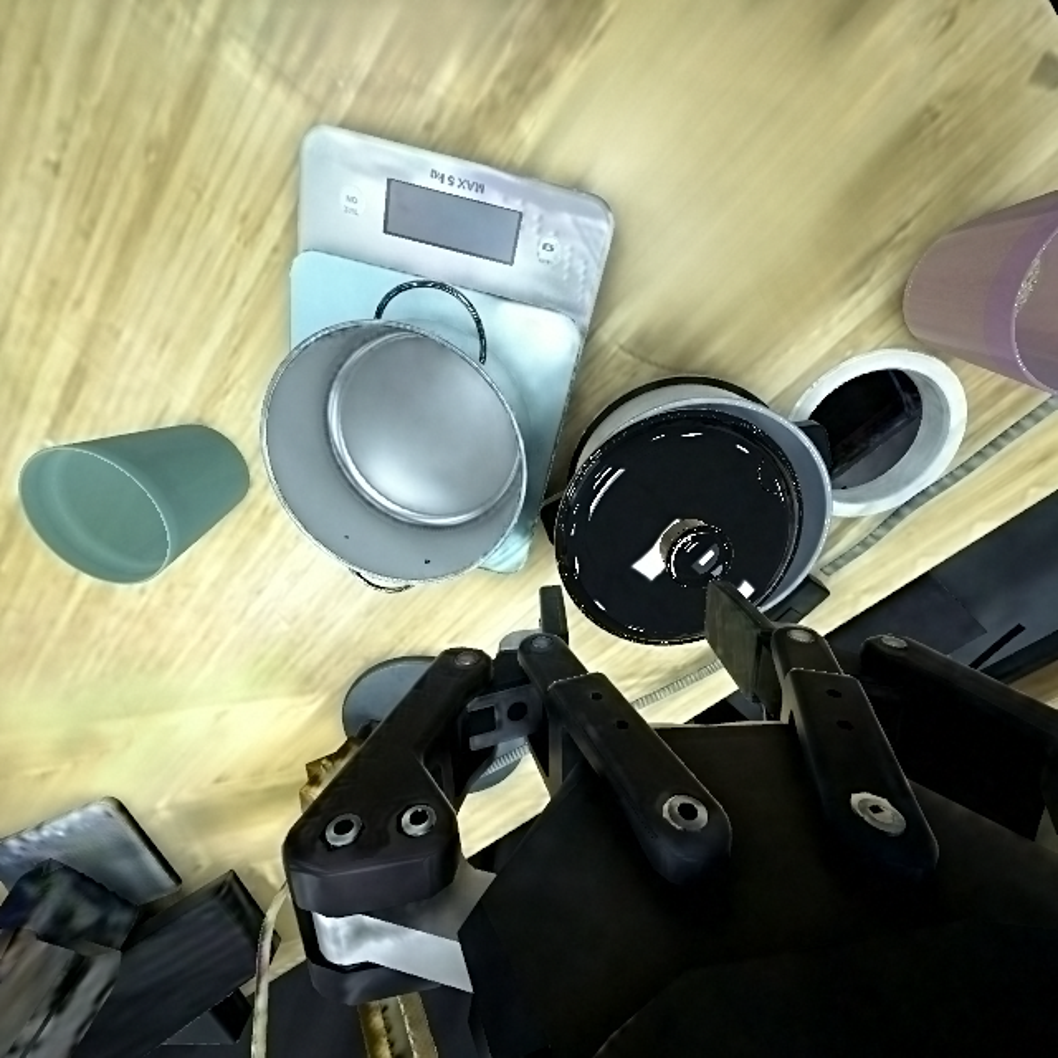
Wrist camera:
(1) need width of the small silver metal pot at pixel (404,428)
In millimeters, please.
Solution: around 123 millimeters
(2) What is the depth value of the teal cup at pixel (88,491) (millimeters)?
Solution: around 269 millimeters
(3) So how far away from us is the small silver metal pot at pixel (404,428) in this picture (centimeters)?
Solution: around 26.2 centimeters
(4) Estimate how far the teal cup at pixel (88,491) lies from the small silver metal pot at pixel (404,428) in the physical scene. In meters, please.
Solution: around 0.179 meters
